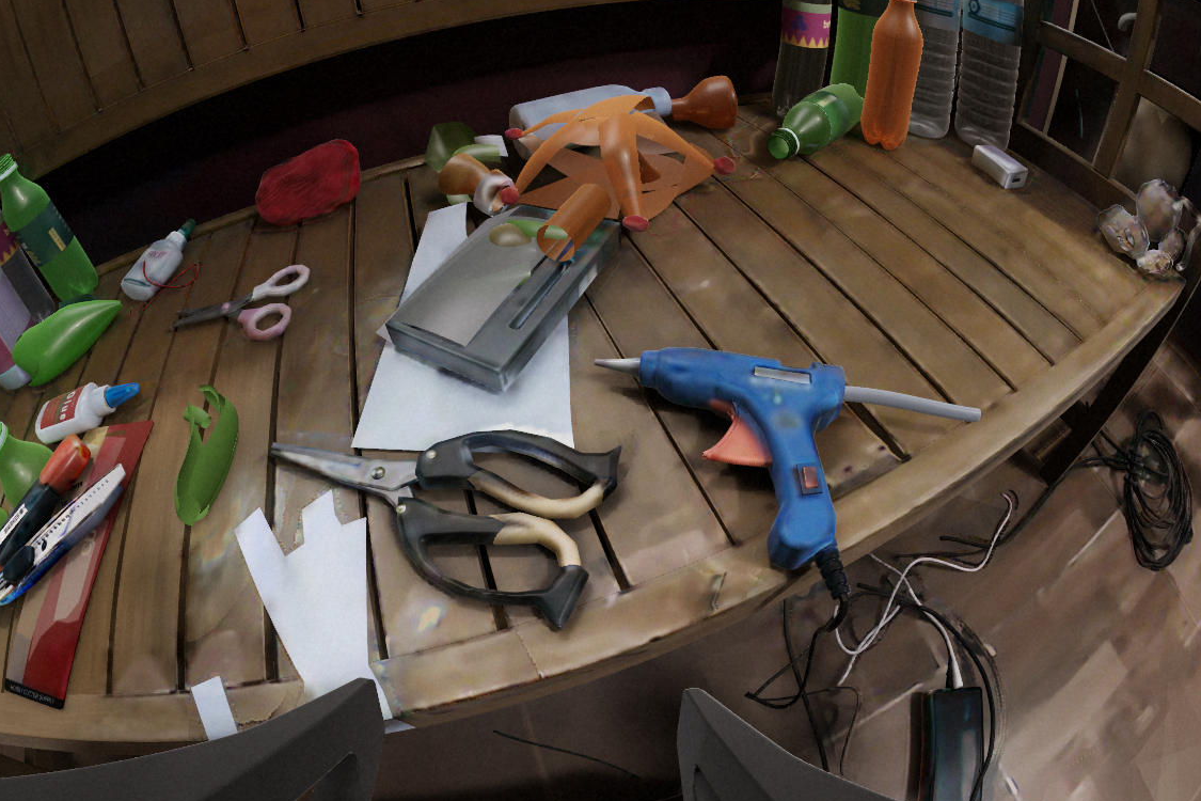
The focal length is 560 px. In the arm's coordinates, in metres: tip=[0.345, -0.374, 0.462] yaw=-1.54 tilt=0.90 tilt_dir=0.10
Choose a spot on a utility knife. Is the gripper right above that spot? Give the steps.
Utility knife: pixel (74, 515)
Going straight down, the gripper lands at: (601, 776)
Error right in the picture ≈ -0.293 m
Error up in the picture ≈ 0.075 m
Picture right, in the arm's axes = (cos(yaw), sin(yaw)) = (cos(-1.54), sin(-1.54)) = (0.031, -1.000)
Picture up, in the arm's axes = (-sin(yaw), cos(yaw)) = (1.000, 0.031)
Move = error right × picture right + error up × picture up = -0.293 × (0.031, -1.000) + 0.075 × (1.000, 0.031) = (0.066, 0.295) m
Goal = tip + move = (0.345, -0.374) + (0.066, 0.295) = (0.411, -0.079) m
Distance to move = √(0.066² + 0.295²) = 0.302 m
Lined up (within 0.02 m)? 0.302 ≥ 0.02, so no
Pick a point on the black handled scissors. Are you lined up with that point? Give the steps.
Black handled scissors: pixel (447, 527)
Going straight down, the gripper lands at: (601, 776)
Error right in the picture ≈ -0.054 m
Error up in the picture ≈ 0.096 m
Picture right, in the arm's axes = (cos(yaw), sin(yaw)) = (cos(-1.54), sin(-1.54)) = (0.031, -1.000)
Picture up, in the arm's axes = (-sin(yaw), cos(yaw)) = (1.000, 0.031)
Move = error right × picture right + error up × picture up = -0.054 × (0.031, -1.000) + 0.096 × (1.000, 0.031) = (0.094, 0.057) m
Goal = tip + move = (0.345, -0.374) + (0.094, 0.057) = (0.439, -0.317) m
Distance to move = √(0.094² + 0.057²) = 0.110 m
Lined up (within 0.02 m)? 0.110 ≥ 0.02, so no
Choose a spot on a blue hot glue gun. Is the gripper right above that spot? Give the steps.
Blue hot glue gun: pixel (797, 404)
Going straight down, the gripper lands at: (601, 776)
Error right in the picture ≈ 0.103 m
Error up in the picture ≈ 0.138 m
Picture right, in the arm's axes = (cos(yaw), sin(yaw)) = (cos(-1.54), sin(-1.54)) = (0.031, -1.000)
Picture up, in the arm's axes = (-sin(yaw), cos(yaw)) = (1.000, 0.031)
Move = error right × picture right + error up × picture up = 0.103 × (0.031, -1.000) + 0.138 × (1.000, 0.031) = (0.141, -0.099) m
Goal = tip + move = (0.345, -0.374) + (0.141, -0.099) = (0.486, -0.473) m
Distance to move = √(0.141² + (-0.099)²) = 0.172 m
Lined up (within 0.02 m)? 0.172 ≥ 0.02, so no
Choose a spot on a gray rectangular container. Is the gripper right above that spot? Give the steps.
Gray rectangular container: pixel (471, 314)
Going straight down, the gripper lands at: (601, 776)
Error right in the picture ≈ -0.056 m
Error up in the picture ≈ 0.218 m
Picture right, in the arm's axes = (cos(yaw), sin(yaw)) = (cos(-1.54), sin(-1.54)) = (0.031, -1.000)
Picture up, in the arm's axes = (-sin(yaw), cos(yaw)) = (1.000, 0.031)
Move = error right × picture right + error up × picture up = -0.056 × (0.031, -1.000) + 0.218 × (1.000, 0.031) = (0.216, 0.063) m
Goal = tip + move = (0.345, -0.374) + (0.216, 0.063) = (0.561, -0.311) m
Distance to move = √(0.216² + 0.063²) = 0.225 m
Lined up (within 0.02 m)? 0.225 ≥ 0.02, so no
